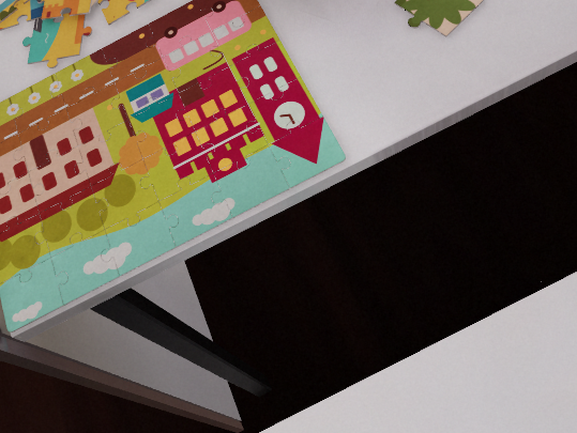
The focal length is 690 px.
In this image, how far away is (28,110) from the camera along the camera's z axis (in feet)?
2.124

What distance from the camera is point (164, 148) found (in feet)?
1.963

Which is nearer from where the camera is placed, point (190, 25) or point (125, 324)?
point (190, 25)

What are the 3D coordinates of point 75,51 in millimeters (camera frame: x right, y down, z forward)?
(-209, -162, 662)

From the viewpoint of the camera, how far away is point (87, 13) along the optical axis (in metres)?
0.674

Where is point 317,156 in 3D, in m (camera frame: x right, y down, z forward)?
(0.024, -0.049, 0.563)

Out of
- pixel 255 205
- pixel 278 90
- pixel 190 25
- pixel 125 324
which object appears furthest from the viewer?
pixel 125 324

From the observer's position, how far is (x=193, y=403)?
1012 mm

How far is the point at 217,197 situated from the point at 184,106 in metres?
0.098

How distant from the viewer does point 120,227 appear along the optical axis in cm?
57.8

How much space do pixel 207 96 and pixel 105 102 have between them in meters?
0.100

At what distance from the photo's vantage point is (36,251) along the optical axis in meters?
0.587

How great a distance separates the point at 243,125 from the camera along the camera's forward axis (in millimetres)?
589

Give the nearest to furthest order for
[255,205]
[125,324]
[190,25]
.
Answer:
[255,205] → [190,25] → [125,324]

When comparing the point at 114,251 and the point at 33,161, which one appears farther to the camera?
the point at 33,161

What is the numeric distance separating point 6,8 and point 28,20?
33 mm

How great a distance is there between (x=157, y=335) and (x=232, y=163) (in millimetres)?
299

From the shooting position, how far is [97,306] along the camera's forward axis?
66.4cm

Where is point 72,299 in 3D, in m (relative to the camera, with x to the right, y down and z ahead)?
(-0.178, 0.068, 0.563)

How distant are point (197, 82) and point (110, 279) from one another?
0.192m

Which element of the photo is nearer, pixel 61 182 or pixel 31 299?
pixel 31 299

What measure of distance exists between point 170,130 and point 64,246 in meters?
0.135

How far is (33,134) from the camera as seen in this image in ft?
2.085
